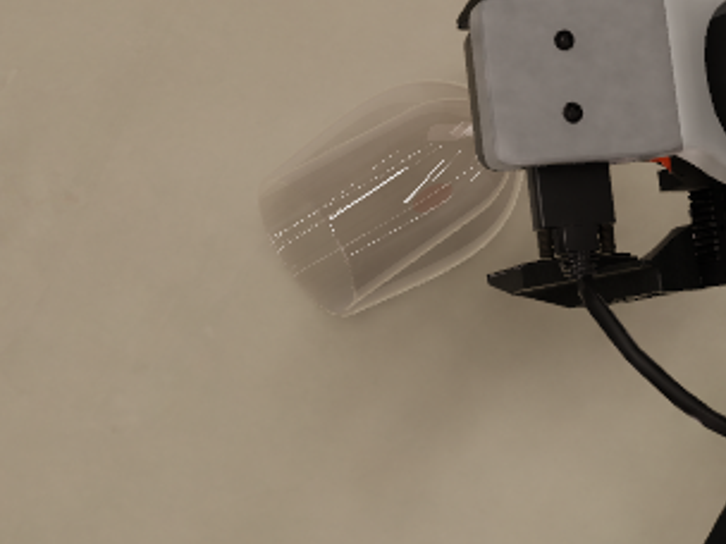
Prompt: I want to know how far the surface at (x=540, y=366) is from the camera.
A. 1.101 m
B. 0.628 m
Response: B. 0.628 m

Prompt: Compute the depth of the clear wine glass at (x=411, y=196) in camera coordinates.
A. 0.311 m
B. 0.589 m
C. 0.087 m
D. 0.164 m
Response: B. 0.589 m

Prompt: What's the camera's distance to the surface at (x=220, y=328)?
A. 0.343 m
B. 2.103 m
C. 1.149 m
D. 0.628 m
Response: D. 0.628 m

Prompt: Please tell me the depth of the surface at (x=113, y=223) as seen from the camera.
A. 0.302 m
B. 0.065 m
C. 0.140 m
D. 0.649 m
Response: D. 0.649 m

